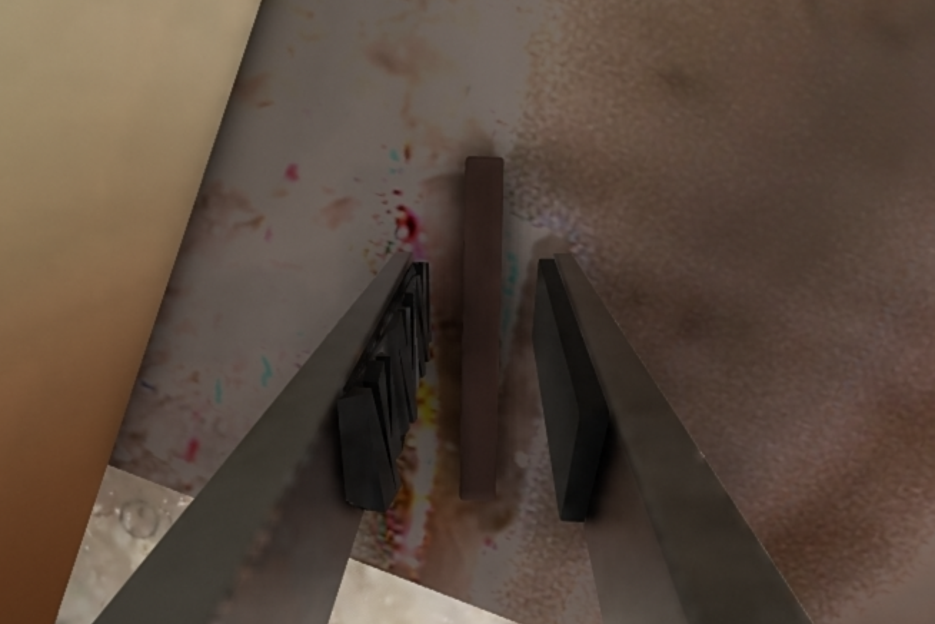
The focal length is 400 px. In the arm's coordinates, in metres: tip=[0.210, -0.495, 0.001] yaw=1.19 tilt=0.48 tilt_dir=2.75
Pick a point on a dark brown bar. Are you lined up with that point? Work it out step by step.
Dark brown bar: at (489, 185)
Spot straight below the gripper: (482, 300)
Gap right in the picture ≈ 0.001 m
Gap up in the picture ≈ 0.027 m
Picture right, in the arm's axes = (cos(yaw), sin(yaw)) = (cos(1.19), sin(1.19)) = (0.372, 0.928)
Picture up, in the arm's axes = (-sin(yaw), cos(yaw)) = (-0.928, 0.372)
Move = gap right × picture right + gap up × picture up = 0.001 × (0.372, 0.928) + 0.027 × (-0.928, 0.372) = (-0.025, 0.011) m
Goal = tip + move = (0.210, -0.495) + (-0.025, 0.011) = (0.185, -0.484) m
Length of the move = √((-0.025)² + 0.011²) = 0.027 m
Lined up (within 0.02 m)? 0.027 ≥ 0.02, so no
